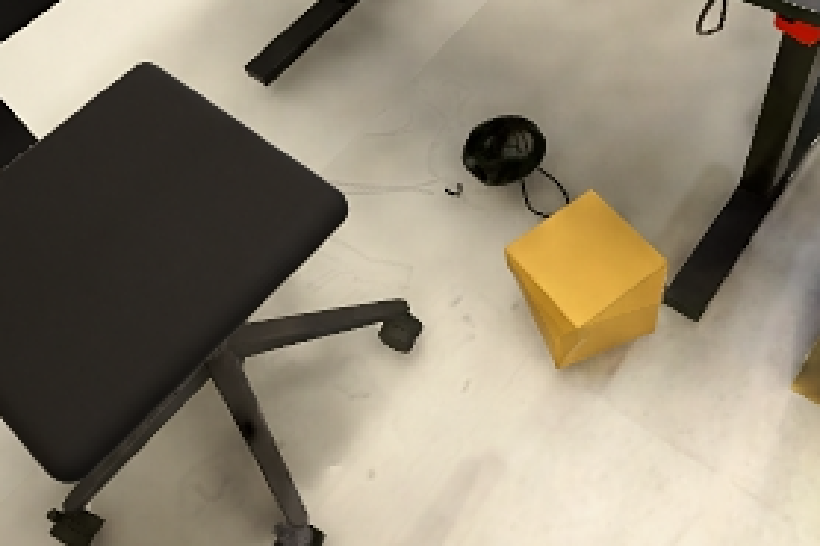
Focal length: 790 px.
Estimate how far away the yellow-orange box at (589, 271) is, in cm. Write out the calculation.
Real size ≈ 23.8 cm
Edge pixels: (561, 210), (623, 342)
Apparent size = √((623 - 561)² + (342 - 210)²) = 146 px
Distance = focal length × real size / apparent size = 790 × 23.8 / 146 = 128.8 cm
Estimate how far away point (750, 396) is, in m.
1.238
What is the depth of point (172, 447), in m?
1.321
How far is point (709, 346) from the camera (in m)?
1.292
